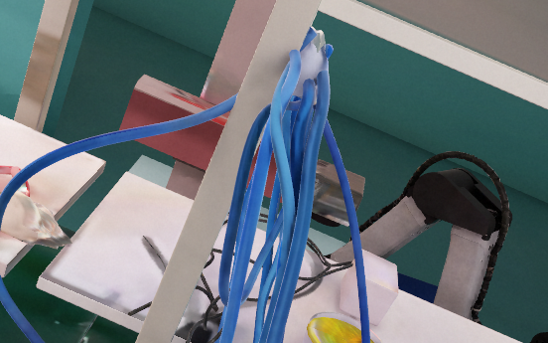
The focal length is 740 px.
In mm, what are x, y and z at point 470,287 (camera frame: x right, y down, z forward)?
(284, 169, 1089)

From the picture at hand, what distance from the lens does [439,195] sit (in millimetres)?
1084

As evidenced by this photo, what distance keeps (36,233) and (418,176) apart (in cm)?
60.9

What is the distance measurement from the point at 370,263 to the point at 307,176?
0.438m

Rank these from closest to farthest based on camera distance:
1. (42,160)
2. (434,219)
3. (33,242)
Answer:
(42,160)
(33,242)
(434,219)

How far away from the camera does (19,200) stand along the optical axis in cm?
76.0

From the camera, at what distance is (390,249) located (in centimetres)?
116.8

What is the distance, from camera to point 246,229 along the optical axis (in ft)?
1.541

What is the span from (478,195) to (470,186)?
0.078 feet

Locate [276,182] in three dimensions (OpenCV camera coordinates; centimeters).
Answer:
(0.2, 1.1, 72.5)

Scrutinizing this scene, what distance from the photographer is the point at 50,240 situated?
761 mm

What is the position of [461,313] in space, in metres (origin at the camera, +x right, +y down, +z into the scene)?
(0.274, 0.208, 1.099)

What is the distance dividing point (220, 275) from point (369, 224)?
2.355ft

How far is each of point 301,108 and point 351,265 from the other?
434mm

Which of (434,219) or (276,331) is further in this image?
(434,219)

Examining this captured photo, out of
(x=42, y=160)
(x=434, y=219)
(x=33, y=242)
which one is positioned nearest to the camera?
(x=42, y=160)

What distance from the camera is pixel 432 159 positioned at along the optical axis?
1117 mm

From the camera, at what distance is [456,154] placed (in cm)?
108.7

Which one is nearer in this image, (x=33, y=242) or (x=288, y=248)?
(x=288, y=248)

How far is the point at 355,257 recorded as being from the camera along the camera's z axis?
674 millimetres

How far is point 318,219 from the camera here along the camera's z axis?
1607mm

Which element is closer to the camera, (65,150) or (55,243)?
(65,150)
